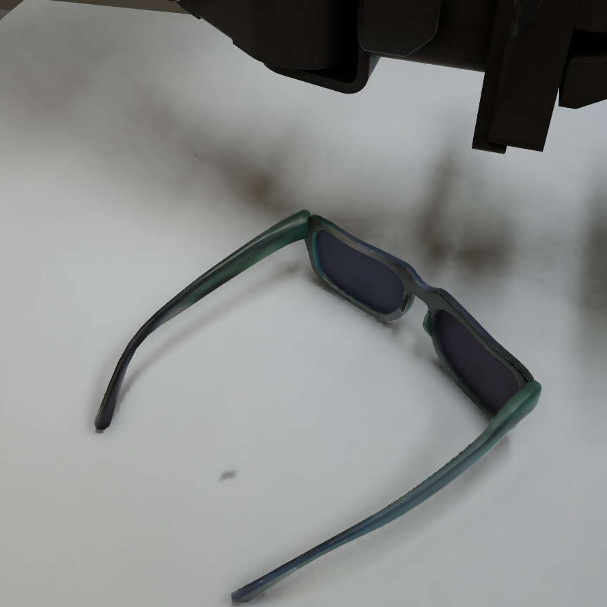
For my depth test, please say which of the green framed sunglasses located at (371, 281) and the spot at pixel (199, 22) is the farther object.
the spot at pixel (199, 22)

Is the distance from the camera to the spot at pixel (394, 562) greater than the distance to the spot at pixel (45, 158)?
no

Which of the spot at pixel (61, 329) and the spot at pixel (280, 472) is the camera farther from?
the spot at pixel (61, 329)

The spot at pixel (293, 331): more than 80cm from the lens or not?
no

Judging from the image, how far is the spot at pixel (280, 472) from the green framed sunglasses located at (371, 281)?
10.5cm

